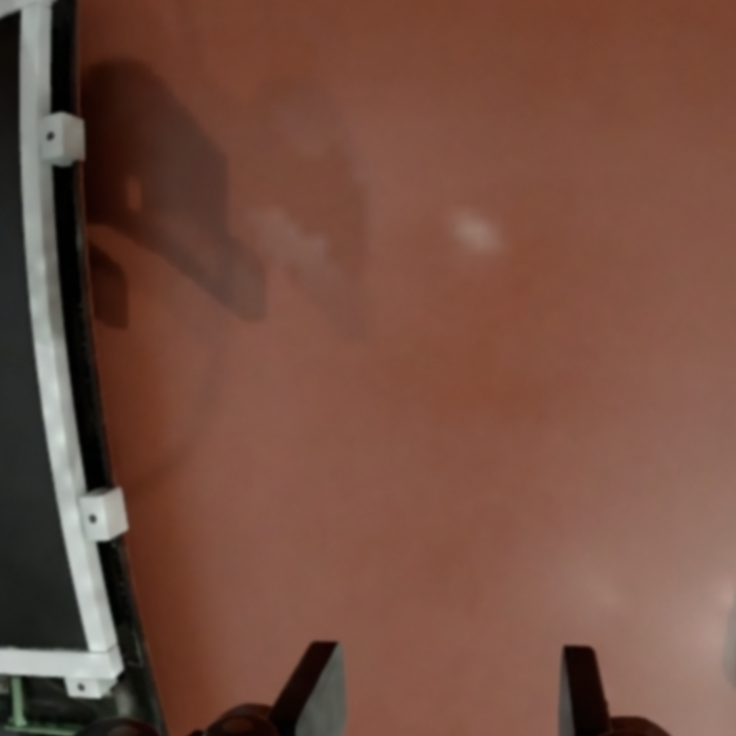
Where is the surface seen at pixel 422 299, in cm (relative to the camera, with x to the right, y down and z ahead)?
(1.9, -2.3, 26.8)

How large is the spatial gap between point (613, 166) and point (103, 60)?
7.85 inches

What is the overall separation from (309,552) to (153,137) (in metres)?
0.168

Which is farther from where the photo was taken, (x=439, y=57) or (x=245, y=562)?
(x=245, y=562)

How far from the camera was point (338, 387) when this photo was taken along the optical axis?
27.6cm

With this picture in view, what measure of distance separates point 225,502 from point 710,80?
0.764 feet

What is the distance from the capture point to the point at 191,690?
11.76 inches

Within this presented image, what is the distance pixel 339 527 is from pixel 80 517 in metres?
0.094

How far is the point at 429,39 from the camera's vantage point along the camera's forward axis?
262 millimetres

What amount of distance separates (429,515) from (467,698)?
0.074m

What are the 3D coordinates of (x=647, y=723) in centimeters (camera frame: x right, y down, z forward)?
(4.6, 5.9, 11.4)

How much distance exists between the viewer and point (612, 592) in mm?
261

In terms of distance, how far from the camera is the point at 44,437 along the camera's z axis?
257 millimetres

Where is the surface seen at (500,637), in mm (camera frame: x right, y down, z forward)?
(48, 98, 270)

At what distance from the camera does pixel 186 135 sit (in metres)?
0.282

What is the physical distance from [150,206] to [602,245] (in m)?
0.165

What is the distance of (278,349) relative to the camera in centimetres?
28.0

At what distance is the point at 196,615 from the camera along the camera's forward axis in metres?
0.295

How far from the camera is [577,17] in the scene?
0.822ft
